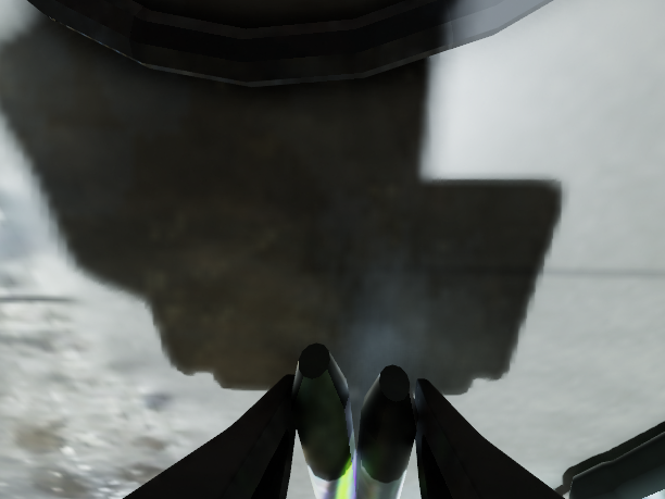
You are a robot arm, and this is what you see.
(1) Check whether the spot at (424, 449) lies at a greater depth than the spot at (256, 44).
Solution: yes
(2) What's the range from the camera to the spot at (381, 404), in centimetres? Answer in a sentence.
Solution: I'd say 9.6 cm.
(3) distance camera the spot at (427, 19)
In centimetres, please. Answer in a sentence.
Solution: That's 6.5 cm.
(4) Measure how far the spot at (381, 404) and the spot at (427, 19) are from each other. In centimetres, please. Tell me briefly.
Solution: approx 8.3 cm
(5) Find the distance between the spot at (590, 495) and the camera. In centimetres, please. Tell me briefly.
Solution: Maybe 13.6 cm.
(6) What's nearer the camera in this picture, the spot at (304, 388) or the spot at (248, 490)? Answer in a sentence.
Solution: Pretty sure it's the spot at (248, 490).
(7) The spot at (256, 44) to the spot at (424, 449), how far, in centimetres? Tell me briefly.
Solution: Around 9.8 cm, point to point.
